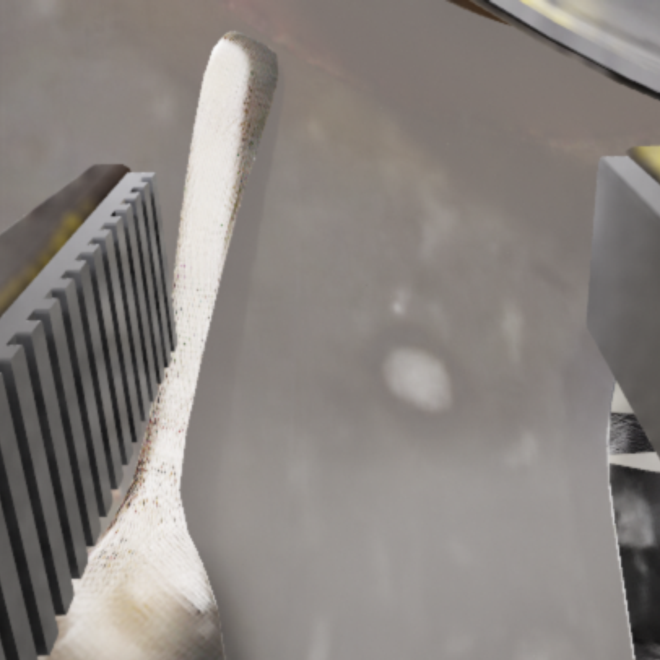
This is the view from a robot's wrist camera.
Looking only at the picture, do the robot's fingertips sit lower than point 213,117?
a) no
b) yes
b
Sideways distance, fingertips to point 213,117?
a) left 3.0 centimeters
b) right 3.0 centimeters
a
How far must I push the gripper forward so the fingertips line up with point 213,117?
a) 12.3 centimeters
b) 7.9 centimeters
b
